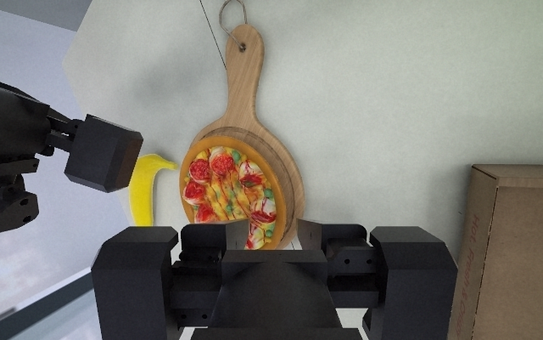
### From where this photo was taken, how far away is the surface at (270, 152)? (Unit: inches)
8.7 in

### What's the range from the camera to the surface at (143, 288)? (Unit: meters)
0.096 m

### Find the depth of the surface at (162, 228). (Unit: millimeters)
117 mm

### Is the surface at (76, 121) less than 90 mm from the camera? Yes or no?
No

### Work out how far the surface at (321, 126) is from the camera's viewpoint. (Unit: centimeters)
19.9 cm

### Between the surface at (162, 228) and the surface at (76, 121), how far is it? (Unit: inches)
5.9 in

